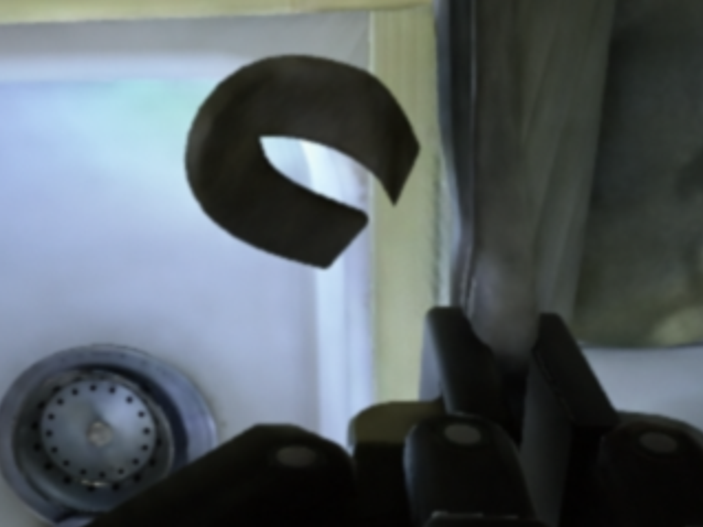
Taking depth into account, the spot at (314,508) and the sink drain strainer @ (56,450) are five hundred twenty millimetres apart.
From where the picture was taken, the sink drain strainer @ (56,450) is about six hundred three millimetres away.
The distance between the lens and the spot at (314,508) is one hundred twelve millimetres.
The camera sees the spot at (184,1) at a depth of three hundred twenty-six millimetres.
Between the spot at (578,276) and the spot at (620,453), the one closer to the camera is the spot at (620,453).
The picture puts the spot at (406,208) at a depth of three hundred fifty-three millimetres.
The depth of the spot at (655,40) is three hundred fifteen millimetres.
